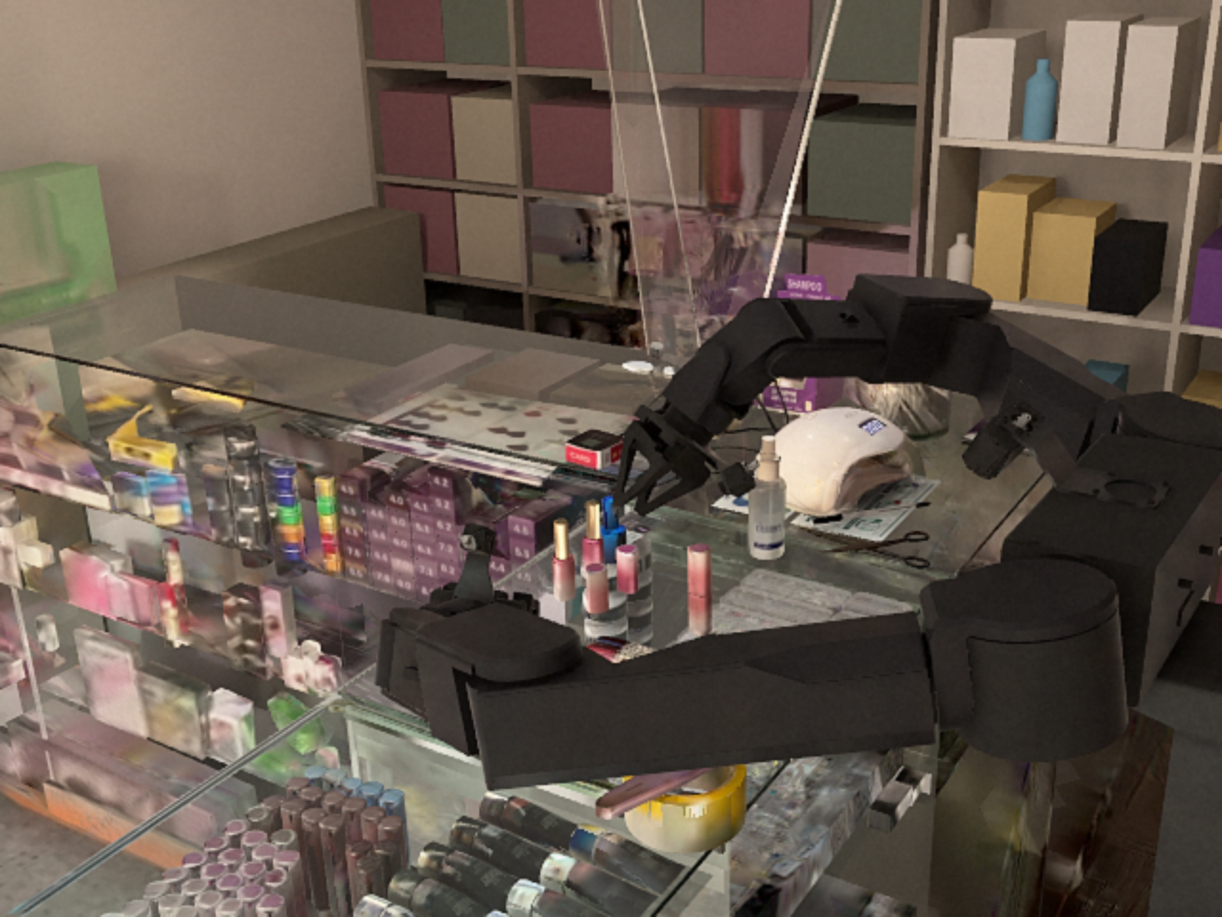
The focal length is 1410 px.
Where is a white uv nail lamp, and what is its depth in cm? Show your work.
Location: (837, 455)
Endpoints: (837, 407), (859, 500)
Span in the image = √((859 - 837)² + (500 - 407)²) = 96 px
Real span ≈ 12.5 cm
Depth = focal length × real span / span in the image = 1410 × 12.5 / 96 = 183.6 cm
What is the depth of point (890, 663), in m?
0.982
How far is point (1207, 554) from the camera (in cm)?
114.9
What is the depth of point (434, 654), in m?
1.107
